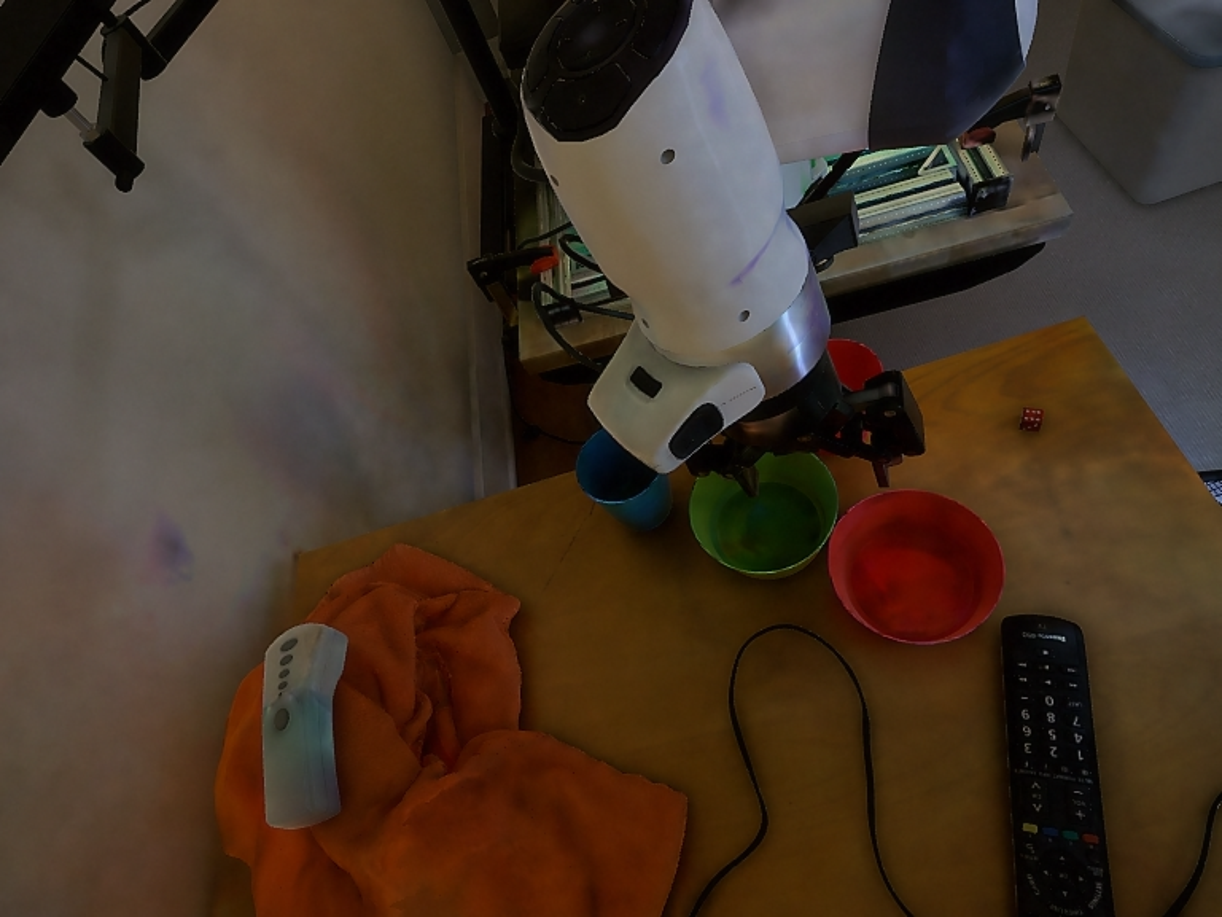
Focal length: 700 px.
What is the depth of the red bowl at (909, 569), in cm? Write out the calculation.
Real size ≈ 11.4 cm
Edge pixels: (891, 638), (939, 495)
Size in pixels = √((939 − 891)² + (638 − 495)²) = 151 px
Depth = focal length × real size ÷ size in pixels = 700 × 11.4 ÷ 151 = 52.8 cm
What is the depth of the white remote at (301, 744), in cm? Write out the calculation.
Real size ≈ 13.1 cm
Edge pixels: (297, 827), (307, 624)
Size in pixels = √((307 − 297)² + (827 − 624)²) = 203 px
Depth = focal length × real size ÷ size in pixels = 700 × 13.1 ÷ 203 = 45.2 cm
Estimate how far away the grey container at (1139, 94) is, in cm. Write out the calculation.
Real size ≈ 34.5 cm
Edge pixels: (1139, 25), (1139, 202)
Size in pixels = 202 − 25 = 177 px
Depth = focal length × real size ÷ size in pixels = 700 × 34.5 ÷ 177 = 136.4 cm
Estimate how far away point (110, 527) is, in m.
0.62
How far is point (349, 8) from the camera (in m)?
1.55
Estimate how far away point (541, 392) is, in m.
1.77
